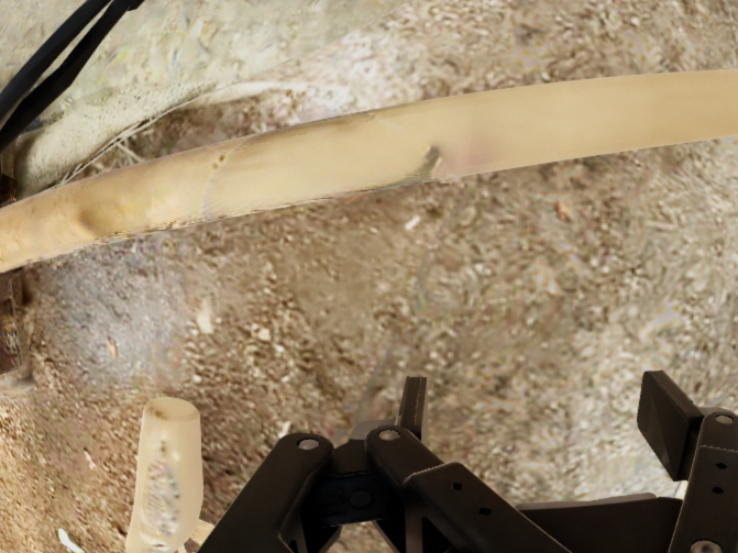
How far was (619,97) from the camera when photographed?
0.651ft

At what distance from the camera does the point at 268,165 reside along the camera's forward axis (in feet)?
0.71

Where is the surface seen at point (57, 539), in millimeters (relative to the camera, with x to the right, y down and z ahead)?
(-290, 238, 345)

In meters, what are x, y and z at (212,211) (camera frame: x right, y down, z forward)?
(-0.077, -0.030, 0.233)

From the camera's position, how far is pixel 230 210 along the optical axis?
0.764 feet

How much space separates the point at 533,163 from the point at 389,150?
0.230 feet

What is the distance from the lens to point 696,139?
8.30 inches

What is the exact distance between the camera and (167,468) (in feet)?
0.89

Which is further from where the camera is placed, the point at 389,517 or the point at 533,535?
the point at 389,517

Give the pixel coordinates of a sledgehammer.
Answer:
(615, 106)

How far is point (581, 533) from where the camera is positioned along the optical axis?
2.96 inches

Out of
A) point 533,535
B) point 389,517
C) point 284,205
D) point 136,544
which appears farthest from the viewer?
point 136,544

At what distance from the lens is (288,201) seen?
23.0 centimetres

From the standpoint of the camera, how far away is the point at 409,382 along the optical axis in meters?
0.15

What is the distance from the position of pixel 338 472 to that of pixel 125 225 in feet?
0.63

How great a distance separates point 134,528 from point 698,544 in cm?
33.4

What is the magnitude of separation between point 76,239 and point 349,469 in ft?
0.72

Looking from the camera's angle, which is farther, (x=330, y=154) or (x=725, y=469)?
(x=330, y=154)
